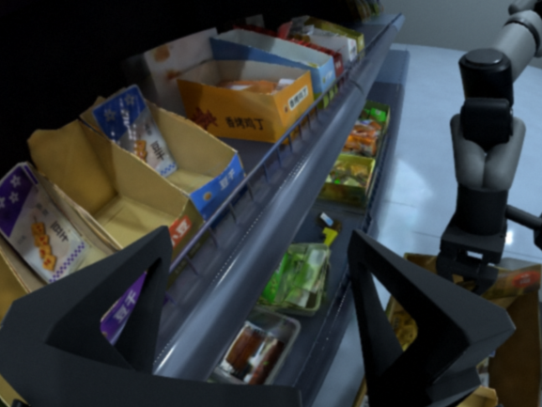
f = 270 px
Distance from the orange snack box at column 199, row 102 to the white purple packet at column 21, row 225?
=> 11.3 inches.
More than 14 inches between the camera and the white purple packet at column 21, row 225?
=> No.
how far is it the spot at pixel column 101, row 293 to the blue open box at column 321, row 79
=> 15.8 inches.
Compare the depth of the orange snack box at column 199, row 102 and the spot at pixel column 114, row 130; which is closer to the camera?
=> The spot at pixel column 114, row 130.
